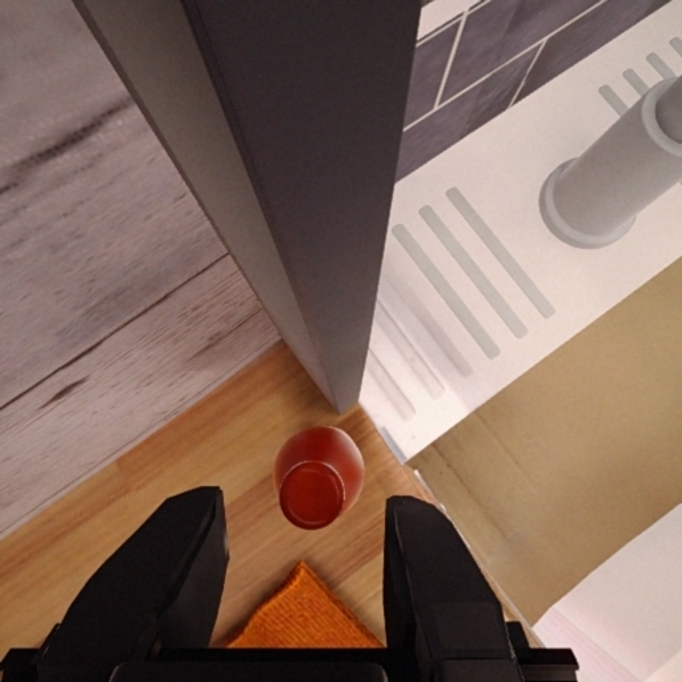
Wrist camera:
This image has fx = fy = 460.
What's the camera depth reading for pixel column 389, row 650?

8 centimeters

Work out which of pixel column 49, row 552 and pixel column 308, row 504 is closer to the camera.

pixel column 308, row 504

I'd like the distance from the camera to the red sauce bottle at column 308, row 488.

11 centimeters

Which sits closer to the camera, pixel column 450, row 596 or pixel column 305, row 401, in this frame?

pixel column 450, row 596

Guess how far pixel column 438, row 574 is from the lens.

9 centimeters

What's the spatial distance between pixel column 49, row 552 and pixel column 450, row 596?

21 centimeters

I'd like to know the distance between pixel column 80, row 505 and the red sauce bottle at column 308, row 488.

16 centimeters

